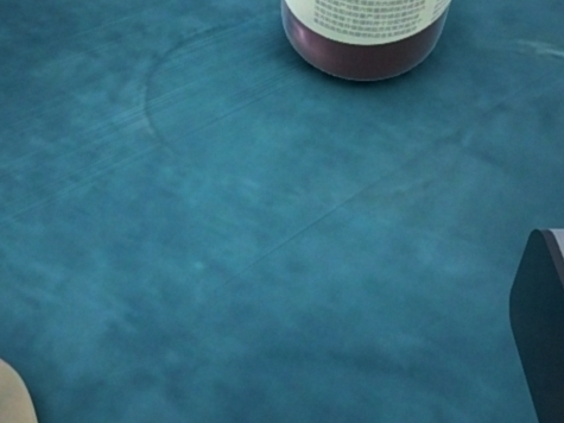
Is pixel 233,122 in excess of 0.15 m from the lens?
yes

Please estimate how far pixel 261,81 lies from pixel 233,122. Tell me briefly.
Around 0.022 m.

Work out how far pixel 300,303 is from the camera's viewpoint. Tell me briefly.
Somewhere near 0.236 m.

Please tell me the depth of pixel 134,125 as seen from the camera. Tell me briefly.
About 0.268 m from the camera.

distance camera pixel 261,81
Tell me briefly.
Roughly 0.278 m.

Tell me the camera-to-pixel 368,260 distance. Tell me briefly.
0.243 m from the camera.

